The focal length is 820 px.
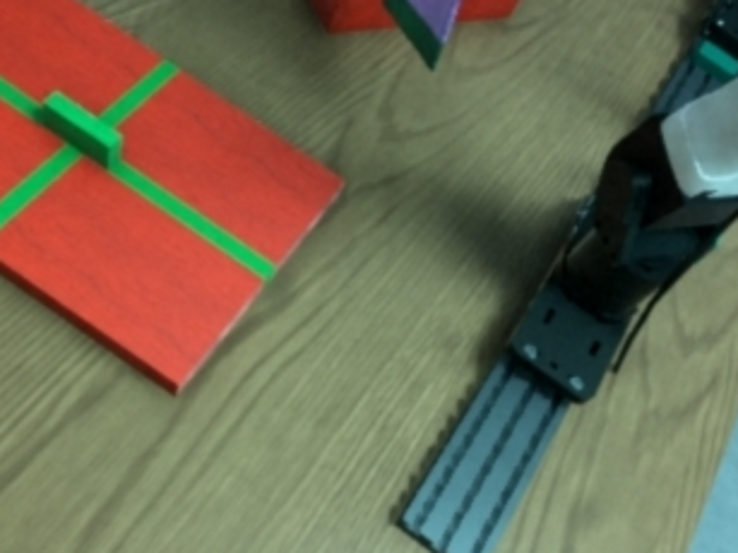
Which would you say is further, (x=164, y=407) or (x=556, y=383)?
(x=556, y=383)

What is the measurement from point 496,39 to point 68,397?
1.757ft

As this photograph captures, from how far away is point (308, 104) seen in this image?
0.692 meters

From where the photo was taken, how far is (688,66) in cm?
87.6

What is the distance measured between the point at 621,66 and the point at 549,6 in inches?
3.79

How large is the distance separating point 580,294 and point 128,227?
0.328 meters

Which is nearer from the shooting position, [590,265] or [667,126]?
[667,126]

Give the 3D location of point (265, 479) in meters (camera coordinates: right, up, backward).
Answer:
(-0.066, -0.129, -0.514)

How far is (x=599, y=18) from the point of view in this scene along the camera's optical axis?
887mm

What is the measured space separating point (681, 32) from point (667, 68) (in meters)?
0.071

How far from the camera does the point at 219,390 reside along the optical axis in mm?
535

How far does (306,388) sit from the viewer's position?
557 millimetres

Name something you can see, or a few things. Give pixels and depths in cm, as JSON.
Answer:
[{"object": "lid", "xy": [176, 212], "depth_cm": 57.1}, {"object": "purple cloth", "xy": [431, 3], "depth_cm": 62.1}]

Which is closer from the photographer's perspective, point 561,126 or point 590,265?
point 590,265

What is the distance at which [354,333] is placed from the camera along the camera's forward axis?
59.2 cm

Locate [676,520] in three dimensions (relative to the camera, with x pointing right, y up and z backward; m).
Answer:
(0.220, -0.176, -0.599)

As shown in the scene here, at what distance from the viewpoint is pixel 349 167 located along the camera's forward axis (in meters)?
0.671

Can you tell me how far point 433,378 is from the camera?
594 mm
